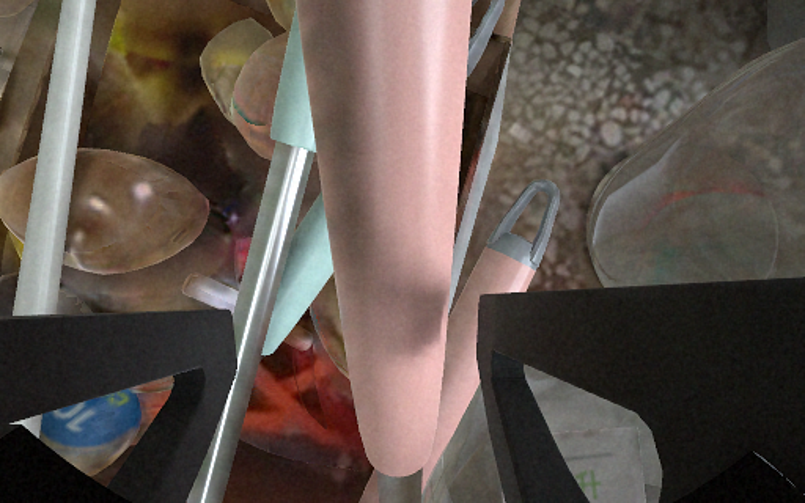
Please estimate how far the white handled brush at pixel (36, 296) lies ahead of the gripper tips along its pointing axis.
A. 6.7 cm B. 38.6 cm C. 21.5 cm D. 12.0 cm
D
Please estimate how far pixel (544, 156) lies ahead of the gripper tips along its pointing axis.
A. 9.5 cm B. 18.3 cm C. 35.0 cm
C
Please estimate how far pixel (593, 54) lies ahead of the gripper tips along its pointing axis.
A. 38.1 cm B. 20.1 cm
A
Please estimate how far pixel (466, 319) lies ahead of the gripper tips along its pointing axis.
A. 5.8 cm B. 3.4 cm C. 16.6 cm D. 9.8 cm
D
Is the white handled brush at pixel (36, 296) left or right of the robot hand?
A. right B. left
B
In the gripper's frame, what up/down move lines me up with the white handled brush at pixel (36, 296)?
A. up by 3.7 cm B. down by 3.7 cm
B
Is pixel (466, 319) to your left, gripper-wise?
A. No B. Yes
A
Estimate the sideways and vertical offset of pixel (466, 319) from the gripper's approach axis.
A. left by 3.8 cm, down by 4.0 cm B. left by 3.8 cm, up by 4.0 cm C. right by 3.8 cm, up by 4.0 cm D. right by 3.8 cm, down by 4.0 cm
D
